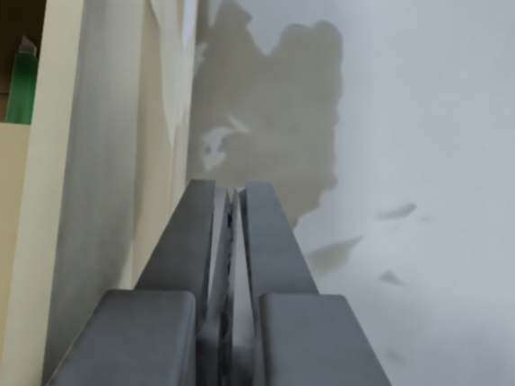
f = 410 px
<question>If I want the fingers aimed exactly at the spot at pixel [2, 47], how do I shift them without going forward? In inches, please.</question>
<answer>Left: 6.7 in, up: 0.7 in.</answer>
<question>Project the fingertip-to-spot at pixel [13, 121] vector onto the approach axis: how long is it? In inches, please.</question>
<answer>8.7 in.</answer>
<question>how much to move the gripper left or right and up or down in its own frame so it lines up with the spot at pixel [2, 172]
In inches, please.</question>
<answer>Left: 3.3 in, down: 0.6 in.</answer>
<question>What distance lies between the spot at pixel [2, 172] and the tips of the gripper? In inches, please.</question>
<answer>4.5 in.</answer>
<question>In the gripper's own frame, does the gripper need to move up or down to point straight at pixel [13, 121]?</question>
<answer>Down.</answer>
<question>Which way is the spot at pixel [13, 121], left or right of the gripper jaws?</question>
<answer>Left.</answer>
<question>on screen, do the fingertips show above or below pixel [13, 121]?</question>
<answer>Below.</answer>
